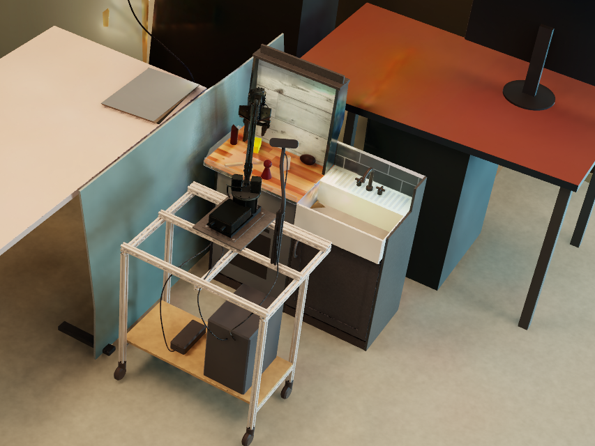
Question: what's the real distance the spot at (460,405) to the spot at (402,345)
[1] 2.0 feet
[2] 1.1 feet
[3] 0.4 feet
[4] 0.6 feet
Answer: 2

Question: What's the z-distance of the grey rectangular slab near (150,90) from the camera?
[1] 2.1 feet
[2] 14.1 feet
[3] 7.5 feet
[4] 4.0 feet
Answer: 2

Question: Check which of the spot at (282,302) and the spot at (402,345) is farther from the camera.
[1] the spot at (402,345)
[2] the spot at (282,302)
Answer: 1

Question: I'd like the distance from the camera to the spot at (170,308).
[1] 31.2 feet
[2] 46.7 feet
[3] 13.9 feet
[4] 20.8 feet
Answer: 3

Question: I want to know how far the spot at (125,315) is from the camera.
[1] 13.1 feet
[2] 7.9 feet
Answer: 1

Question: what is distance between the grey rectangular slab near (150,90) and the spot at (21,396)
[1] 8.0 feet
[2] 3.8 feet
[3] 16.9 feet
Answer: 2

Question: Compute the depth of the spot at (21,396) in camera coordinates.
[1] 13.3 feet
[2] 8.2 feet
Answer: 1

